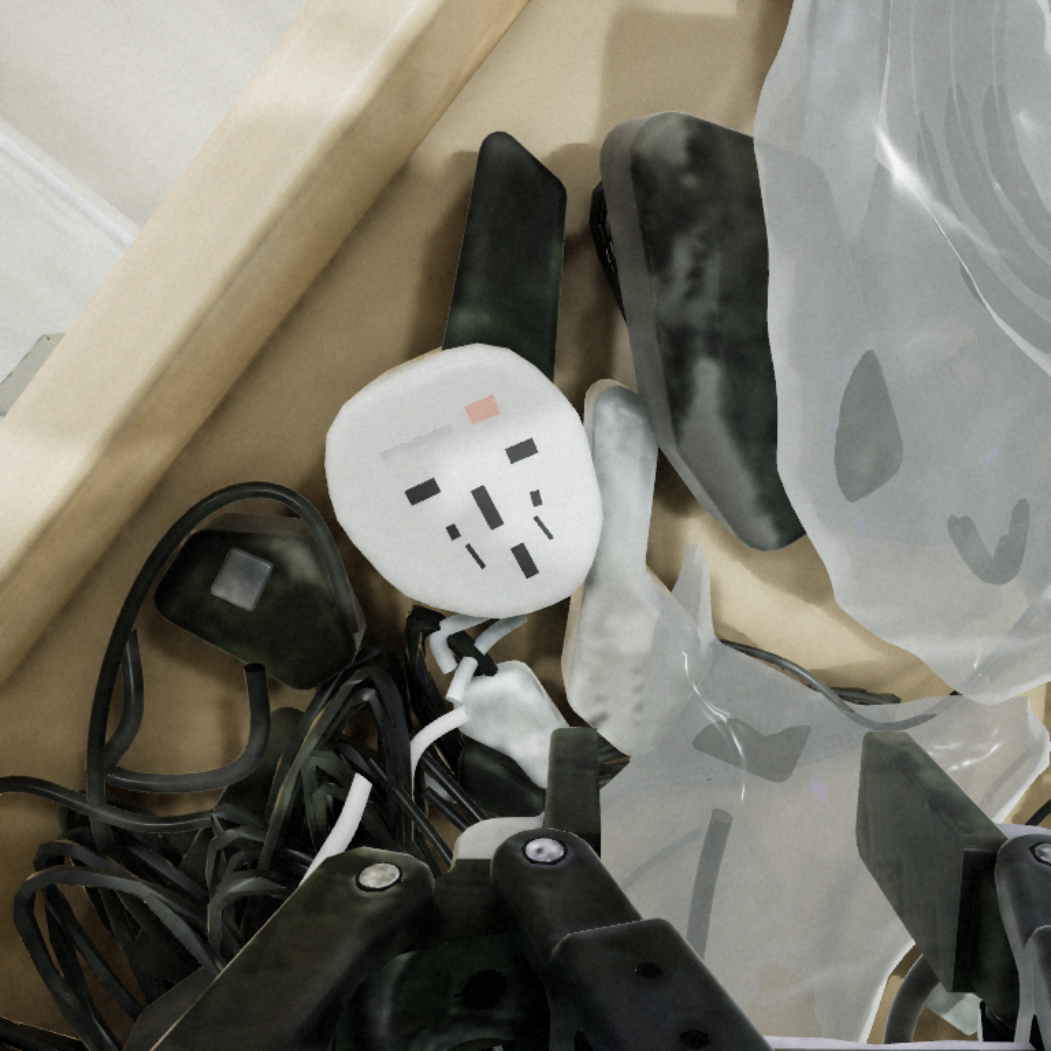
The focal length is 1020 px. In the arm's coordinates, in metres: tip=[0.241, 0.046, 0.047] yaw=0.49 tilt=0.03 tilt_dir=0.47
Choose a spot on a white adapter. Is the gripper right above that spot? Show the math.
White adapter: at (491, 481)
Where the gripper would land: (670, 662)
Offset right in the picture ≈ -0.040 m
Offset up in the picture ≈ 0.040 m
Picture right, in the arm's axes = (cos(yaw), sin(yaw)) = (cos(0.49), sin(0.49)) = (0.882, 0.471)
Picture up, in the arm's axes = (-sin(yaw), cos(yaw)) = (-0.471, 0.882)
Move = offset right · picture right + offset up · picture up = -0.040 · (0.882, 0.471) + 0.040 · (-0.471, 0.882) = (-0.054, 0.016) m
New position = tip + move = (0.241, 0.046) + (-0.054, 0.016) = (0.187, 0.062) m
Distance to move = √((-0.054)² + 0.016²) = 0.056 m
Lined up (within 0.02 m)? 0.056 ≥ 0.02, so no
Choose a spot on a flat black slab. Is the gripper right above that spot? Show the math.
Flat black slab: at (528, 200)
Where the gripper would land: (670, 662)
Offset right in the picture ≈ -0.033 m
Offset up in the picture ≈ 0.096 m
Picture right, in the arm's axes = (cos(yaw), sin(yaw)) = (cos(0.49), sin(0.49)) = (0.882, 0.471)
Picture up, in the arm's axes = (-sin(yaw), cos(yaw)) = (-0.471, 0.882)
Move = offset right · picture right + offset up · picture up = -0.033 · (0.882, 0.471) + 0.096 · (-0.471, 0.882) = (-0.074, 0.069) m
New position = tip + move = (0.241, 0.046) + (-0.074, 0.069) = (0.167, 0.115) m
Distance to move = √((-0.074)² + 0.069²) = 0.101 m
Lined up (within 0.02 m)? 0.101 ≥ 0.02, so no
